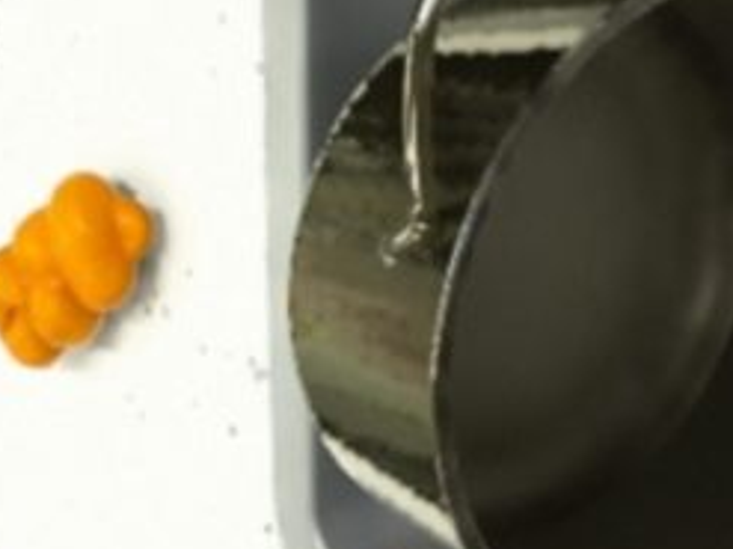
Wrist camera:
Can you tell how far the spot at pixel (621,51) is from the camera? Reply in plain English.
Measured from the camera, the spot at pixel (621,51) is 345 millimetres away.
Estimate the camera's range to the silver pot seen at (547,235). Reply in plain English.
The z-distance from the camera to the silver pot seen at (547,235) is 345 millimetres.
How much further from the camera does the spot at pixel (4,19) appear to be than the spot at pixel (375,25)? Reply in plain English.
Measured from the camera, the spot at pixel (4,19) sits behind the spot at pixel (375,25) by 84 millimetres.
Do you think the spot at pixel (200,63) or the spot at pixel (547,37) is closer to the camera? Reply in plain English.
In this photo, of the spot at pixel (200,63) and the spot at pixel (547,37), the one closer to the camera is the spot at pixel (547,37).
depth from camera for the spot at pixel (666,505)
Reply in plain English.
The spot at pixel (666,505) lies at roughly 345 millimetres from the camera.
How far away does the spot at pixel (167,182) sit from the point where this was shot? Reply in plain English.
The spot at pixel (167,182) lies at roughly 406 millimetres from the camera.
